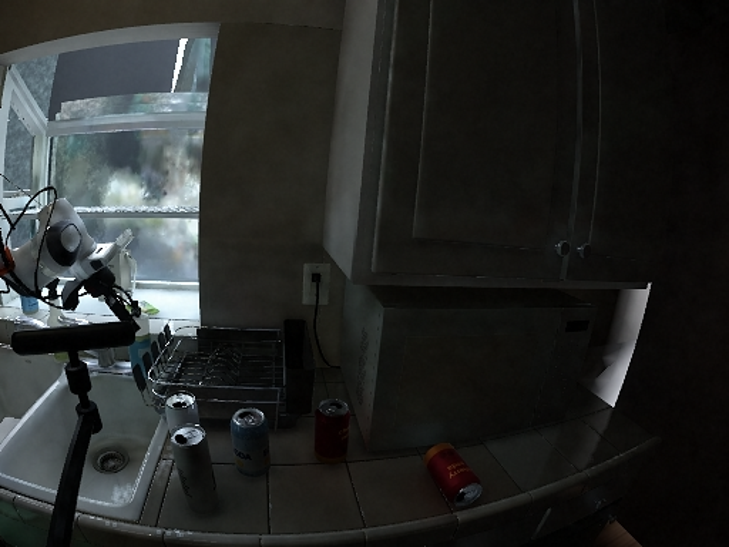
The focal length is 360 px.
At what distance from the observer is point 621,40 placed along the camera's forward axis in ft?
1.738

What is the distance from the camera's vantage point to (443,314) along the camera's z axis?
24.03 inches

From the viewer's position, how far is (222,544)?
39.1cm

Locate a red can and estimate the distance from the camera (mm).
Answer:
(338, 436), 596 mm

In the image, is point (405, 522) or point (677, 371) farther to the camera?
point (677, 371)

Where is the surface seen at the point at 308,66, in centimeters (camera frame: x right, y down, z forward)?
(-14.5, -53.3, 80.8)

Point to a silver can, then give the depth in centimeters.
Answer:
(192, 469), 41.6 centimeters

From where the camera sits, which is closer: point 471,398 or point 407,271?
point 407,271

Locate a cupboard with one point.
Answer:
(640, 180)

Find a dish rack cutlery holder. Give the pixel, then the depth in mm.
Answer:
(294, 345), 957 mm

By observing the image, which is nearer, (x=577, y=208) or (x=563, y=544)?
(x=577, y=208)

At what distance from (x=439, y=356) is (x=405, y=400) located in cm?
10.6

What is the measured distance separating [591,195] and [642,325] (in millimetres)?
1223

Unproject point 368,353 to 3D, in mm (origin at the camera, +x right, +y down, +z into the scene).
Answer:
(7, 155, 678)

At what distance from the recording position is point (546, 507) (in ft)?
1.768

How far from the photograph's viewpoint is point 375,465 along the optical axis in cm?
62.6

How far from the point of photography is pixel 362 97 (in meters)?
0.538

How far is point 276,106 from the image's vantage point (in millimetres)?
817

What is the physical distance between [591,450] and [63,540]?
3.082 ft

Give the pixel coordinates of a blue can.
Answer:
(255, 457)

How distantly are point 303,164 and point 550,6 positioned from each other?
0.678 metres

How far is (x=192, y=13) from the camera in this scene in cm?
69.6
